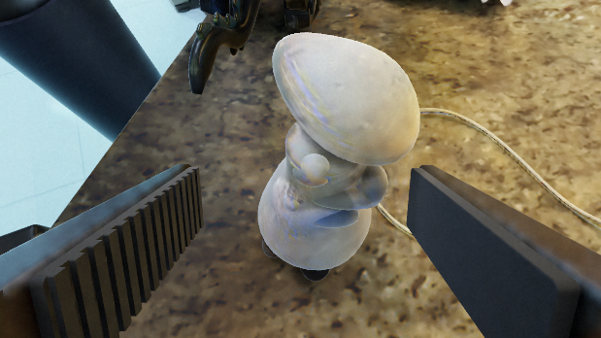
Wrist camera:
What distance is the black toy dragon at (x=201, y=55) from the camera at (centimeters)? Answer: 17.7
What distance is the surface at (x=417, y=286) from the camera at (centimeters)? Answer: 20.5
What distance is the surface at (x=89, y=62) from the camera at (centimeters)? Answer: 49.3
